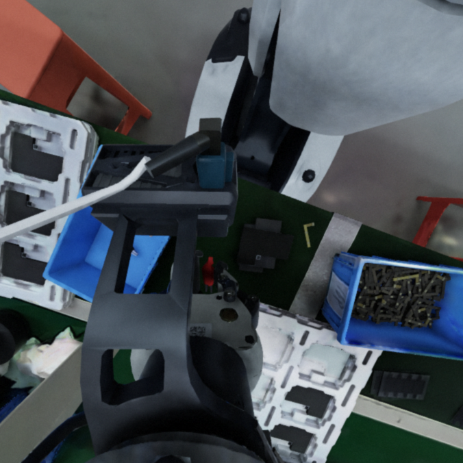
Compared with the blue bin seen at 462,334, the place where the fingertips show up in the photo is higher.
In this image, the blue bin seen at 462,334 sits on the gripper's right.
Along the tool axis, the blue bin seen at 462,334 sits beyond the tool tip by 0.4 in.
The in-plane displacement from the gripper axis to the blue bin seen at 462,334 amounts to 15.4 in right and 4.7 in down.
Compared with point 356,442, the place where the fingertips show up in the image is higher.
